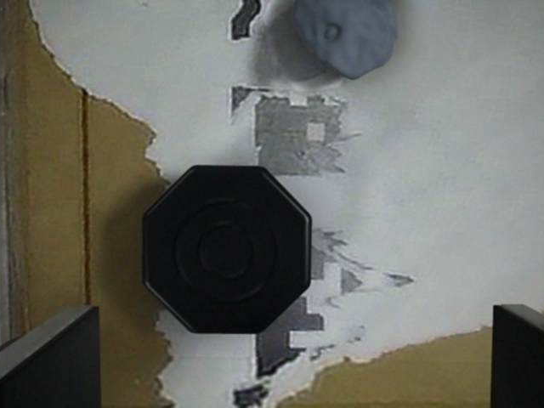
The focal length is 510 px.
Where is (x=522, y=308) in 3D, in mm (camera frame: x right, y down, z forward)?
(47, 20, 97)

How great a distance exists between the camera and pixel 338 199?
0.179m

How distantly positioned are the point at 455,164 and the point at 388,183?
0.024 m

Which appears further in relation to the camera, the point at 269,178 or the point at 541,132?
the point at 541,132

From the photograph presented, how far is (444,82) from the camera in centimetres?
17.9

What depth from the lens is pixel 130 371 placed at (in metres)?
0.179

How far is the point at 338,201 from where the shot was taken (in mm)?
179

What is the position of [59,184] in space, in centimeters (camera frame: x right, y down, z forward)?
(-7.3, -0.7, 17.5)

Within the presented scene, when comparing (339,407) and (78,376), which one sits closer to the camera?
(78,376)

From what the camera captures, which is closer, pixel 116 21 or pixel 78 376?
pixel 78 376

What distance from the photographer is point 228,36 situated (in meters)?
0.175

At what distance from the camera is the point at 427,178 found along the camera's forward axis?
0.180 metres

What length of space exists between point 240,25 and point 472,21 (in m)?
0.080

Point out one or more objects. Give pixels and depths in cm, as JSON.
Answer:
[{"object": "black octagonal container", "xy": [205, 239], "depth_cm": 15.1}]

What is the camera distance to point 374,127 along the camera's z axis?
0.178 metres

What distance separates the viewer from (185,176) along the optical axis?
0.150 meters

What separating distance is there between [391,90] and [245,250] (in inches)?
3.04

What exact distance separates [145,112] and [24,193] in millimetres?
50
